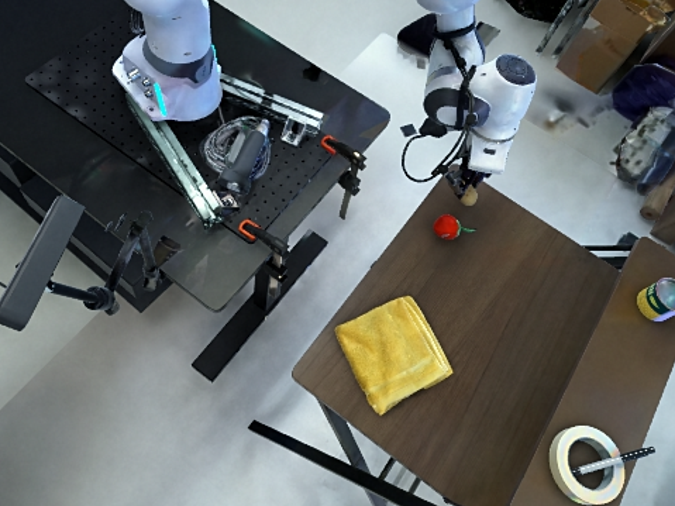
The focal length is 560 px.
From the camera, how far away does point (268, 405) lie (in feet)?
5.526

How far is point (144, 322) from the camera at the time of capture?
172.9cm

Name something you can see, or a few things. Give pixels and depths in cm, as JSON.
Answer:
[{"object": "dark grey cylinder", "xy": [245, 144], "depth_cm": 106.4}, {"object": "yellow towel", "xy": [391, 334], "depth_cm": 105.9}]

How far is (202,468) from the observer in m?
1.580

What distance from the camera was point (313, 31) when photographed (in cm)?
238.6

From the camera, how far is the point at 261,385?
1.706m

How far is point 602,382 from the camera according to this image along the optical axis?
97.7 centimetres

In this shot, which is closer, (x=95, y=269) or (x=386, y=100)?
(x=95, y=269)

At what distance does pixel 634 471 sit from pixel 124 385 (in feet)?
5.209

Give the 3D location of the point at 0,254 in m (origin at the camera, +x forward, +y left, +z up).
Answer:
(1.745, 1.070, -0.004)

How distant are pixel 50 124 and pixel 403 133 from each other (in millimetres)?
1421

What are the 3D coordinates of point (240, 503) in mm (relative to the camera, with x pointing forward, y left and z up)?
(1558, 270, -693)

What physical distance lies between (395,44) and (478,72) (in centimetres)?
163.5

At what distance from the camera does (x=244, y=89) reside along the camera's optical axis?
1.157 meters

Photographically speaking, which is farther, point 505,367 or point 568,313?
point 568,313

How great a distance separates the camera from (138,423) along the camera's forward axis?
1.602 m

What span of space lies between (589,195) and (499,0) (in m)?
1.100

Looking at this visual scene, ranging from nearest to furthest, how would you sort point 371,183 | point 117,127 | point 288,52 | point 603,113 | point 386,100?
point 117,127
point 288,52
point 371,183
point 386,100
point 603,113
